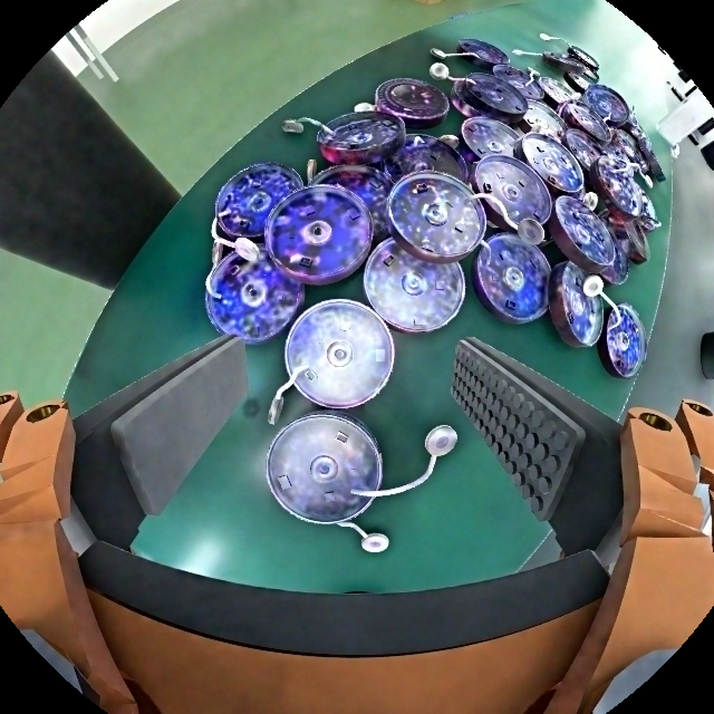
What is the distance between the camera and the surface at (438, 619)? I'd say 1.4 cm.
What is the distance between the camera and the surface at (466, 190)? I'd say 15.9 cm.
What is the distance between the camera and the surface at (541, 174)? I'd say 16.7 cm.
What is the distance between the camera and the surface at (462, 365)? I'd say 9.1 cm.
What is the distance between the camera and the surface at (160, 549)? I'd say 16.5 cm.
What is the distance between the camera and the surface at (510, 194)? I'd say 16.3 cm.
